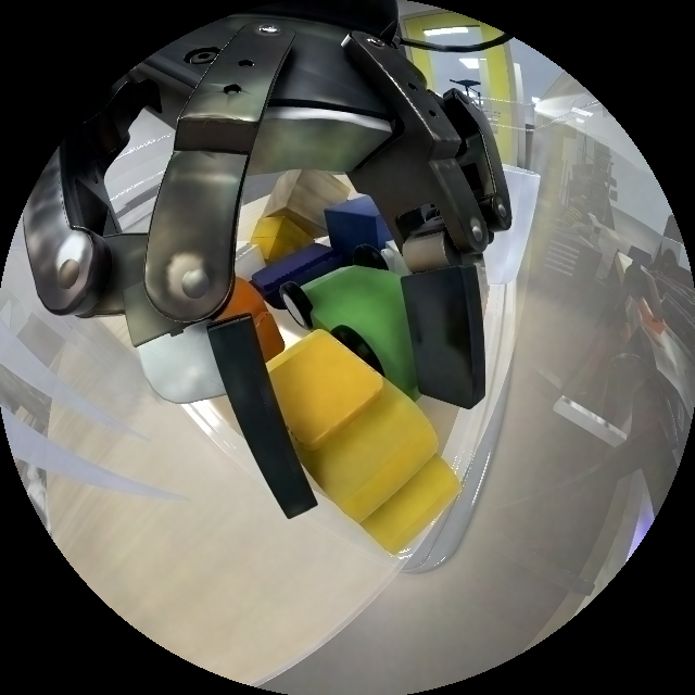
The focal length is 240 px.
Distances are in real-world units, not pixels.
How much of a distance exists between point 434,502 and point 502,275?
14.9 centimetres

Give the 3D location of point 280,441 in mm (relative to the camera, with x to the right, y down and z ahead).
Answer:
(-10, 14, 34)

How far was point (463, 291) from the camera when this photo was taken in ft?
0.16

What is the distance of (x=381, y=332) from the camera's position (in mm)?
97

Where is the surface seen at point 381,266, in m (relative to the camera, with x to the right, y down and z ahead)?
(0.019, -0.045, 0.130)

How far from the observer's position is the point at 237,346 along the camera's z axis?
0.03 meters

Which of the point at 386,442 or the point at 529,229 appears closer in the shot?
the point at 386,442

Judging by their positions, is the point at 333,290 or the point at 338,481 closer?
the point at 338,481

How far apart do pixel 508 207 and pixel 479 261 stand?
22 mm

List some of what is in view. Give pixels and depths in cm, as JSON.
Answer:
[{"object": "yellow toy block", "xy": [354, 433], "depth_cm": 5.7}]

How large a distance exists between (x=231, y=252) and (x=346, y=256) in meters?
0.15

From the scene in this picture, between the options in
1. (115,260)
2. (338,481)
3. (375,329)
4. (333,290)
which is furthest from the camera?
(333,290)

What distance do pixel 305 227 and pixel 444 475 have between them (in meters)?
0.20

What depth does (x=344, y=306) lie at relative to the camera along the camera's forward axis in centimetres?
11.2

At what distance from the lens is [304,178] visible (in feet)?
0.51

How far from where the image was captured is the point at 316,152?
4.3 cm

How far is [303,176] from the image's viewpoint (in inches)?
6.02

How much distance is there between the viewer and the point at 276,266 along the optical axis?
0.520 feet
